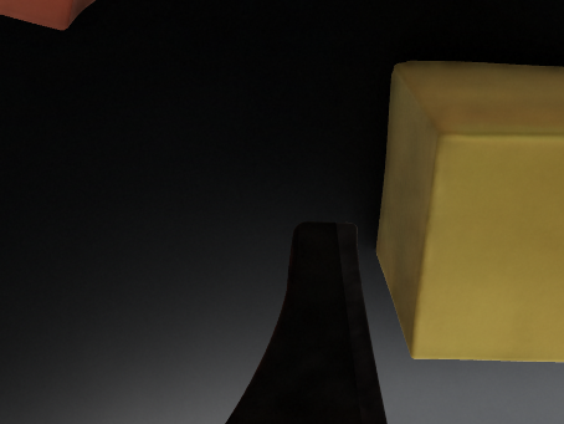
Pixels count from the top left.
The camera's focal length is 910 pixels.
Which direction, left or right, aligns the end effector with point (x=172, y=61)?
Left.
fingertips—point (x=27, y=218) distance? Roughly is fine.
9 centimeters.
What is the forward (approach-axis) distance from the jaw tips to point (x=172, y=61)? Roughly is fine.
4 centimeters.
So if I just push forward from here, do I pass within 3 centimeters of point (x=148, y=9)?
No.
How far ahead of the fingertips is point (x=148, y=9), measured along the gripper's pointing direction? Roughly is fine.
5 centimeters.
